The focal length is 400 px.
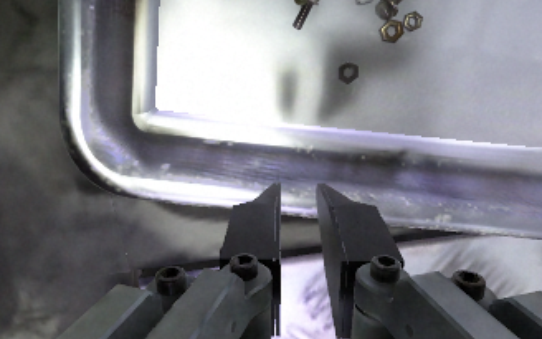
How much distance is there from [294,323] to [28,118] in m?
0.158

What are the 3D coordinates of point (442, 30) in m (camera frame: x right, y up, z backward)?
(0.069, 0.055, -0.168)

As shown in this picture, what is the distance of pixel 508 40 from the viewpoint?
169 mm

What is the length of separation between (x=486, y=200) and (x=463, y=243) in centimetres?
3.0

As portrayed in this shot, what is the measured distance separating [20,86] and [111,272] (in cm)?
9.4

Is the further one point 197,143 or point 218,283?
point 197,143

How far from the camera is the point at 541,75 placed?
171 millimetres

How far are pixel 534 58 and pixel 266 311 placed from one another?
0.529 ft

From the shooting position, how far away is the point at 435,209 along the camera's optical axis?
0.162m

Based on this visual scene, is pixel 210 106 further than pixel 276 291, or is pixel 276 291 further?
pixel 210 106

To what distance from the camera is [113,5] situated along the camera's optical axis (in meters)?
0.160

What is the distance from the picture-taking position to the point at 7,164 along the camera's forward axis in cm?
18.2

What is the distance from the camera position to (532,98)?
0.566 feet

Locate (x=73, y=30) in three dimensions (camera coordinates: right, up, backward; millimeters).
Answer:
(-75, 52, -151)

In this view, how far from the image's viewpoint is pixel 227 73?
0.561ft

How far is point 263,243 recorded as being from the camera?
3.35 inches
